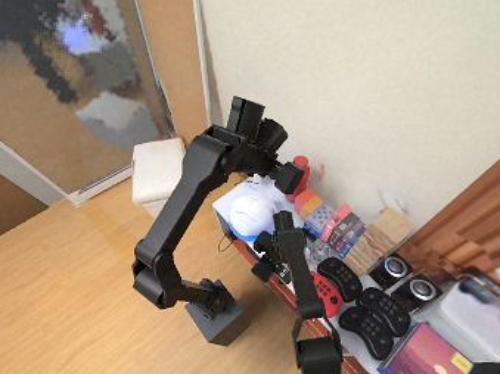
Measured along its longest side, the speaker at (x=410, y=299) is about 16.4 cm.
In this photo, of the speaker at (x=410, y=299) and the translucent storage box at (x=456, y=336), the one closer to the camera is the translucent storage box.
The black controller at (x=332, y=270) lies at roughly 76.3 cm from the camera.
